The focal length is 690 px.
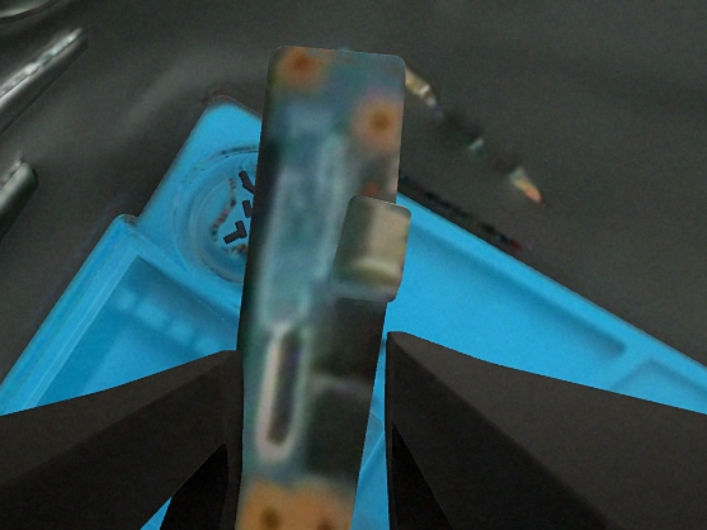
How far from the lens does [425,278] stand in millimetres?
183

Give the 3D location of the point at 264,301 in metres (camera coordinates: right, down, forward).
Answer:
(-0.013, 0.005, 0.101)

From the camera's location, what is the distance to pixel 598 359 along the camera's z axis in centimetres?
18.0

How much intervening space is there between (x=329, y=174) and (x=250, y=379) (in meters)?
0.032

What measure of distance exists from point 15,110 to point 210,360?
0.465ft

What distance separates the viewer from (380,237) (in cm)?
9.6

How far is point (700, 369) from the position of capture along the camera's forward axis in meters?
0.180

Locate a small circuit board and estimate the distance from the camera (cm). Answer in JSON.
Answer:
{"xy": [330, 351], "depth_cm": 9.9}

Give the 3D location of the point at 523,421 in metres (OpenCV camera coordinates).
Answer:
(0.009, 0.009, 0.038)

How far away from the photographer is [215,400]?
78 mm

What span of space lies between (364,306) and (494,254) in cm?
9.3

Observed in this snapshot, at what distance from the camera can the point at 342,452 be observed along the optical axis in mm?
97

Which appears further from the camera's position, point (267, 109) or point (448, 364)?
point (267, 109)

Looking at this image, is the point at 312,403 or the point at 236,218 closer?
the point at 312,403

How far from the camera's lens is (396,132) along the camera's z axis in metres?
0.104

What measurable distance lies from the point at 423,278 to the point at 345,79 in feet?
0.283

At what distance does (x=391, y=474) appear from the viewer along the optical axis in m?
0.084

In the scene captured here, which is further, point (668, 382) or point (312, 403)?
point (668, 382)
